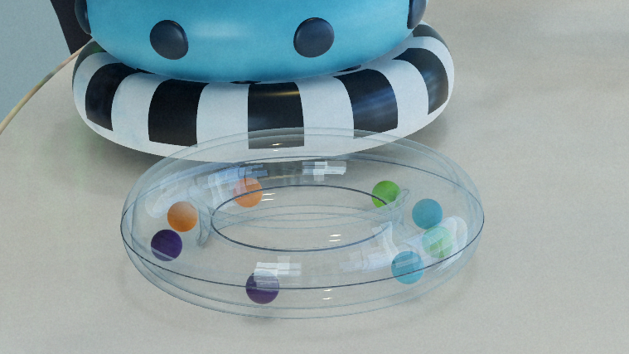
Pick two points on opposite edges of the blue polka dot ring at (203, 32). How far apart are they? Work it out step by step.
Physical size ≈ 9.2 cm
Edge pixels: (76, 15), (424, 11)
Size in the image = √((424 − 76)² + (15 − 11)²) = 348 px
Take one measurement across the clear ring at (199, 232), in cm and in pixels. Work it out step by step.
Physical size ≈ 8.2 cm
Edge pixels: (120, 229), (484, 216)
Size in the image = √((484 − 120)² + (229 − 216)²) = 364 px
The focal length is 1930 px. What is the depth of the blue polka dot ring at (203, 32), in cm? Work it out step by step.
Distance = focal length × physical size ÷ size in the image = 1930 × 9.2 ÷ 348 = 51.0 cm
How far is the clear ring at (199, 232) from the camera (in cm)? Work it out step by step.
Distance = focal length × physical size ÷ size in the image = 1930 × 8.2 ÷ 364 = 43.5 cm
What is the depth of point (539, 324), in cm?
41.3
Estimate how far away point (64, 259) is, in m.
0.46
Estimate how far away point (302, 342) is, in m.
0.41
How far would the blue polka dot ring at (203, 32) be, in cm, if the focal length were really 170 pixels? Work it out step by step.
Distance = focal length × physical size ÷ size in the image = 170 × 9.2 ÷ 348 = 4.5 cm
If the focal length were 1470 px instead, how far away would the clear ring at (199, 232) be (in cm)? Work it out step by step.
Distance = focal length × physical size ÷ size in the image = 1470 × 8.2 ÷ 364 = 33.1 cm
